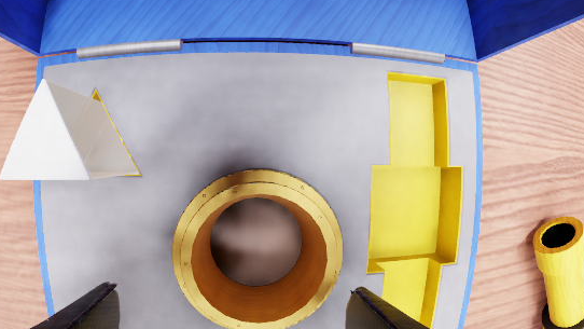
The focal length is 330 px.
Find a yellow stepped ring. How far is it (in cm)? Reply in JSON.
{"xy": [276, 279], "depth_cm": 12.7}
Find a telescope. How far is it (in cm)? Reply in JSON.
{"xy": [568, 297], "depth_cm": 11.3}
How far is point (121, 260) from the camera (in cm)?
11.2
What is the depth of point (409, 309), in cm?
12.6
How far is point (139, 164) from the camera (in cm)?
11.1
